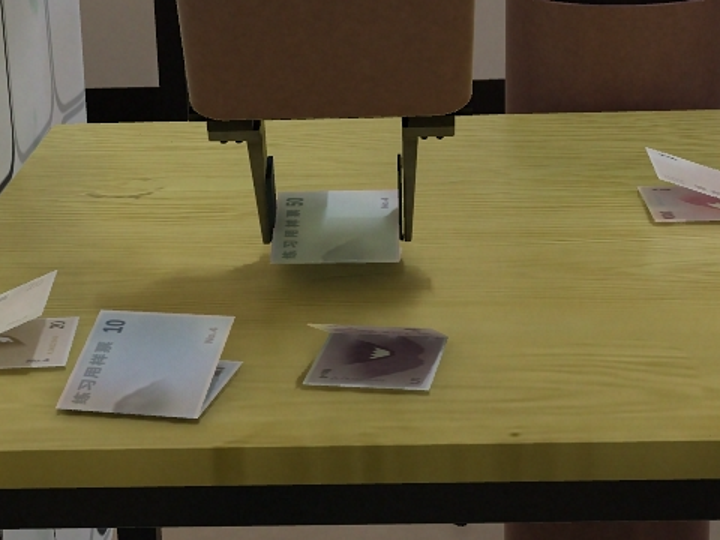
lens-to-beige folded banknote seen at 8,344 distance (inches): 33.2
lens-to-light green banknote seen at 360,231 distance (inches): 36.6
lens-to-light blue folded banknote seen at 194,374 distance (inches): 30.5
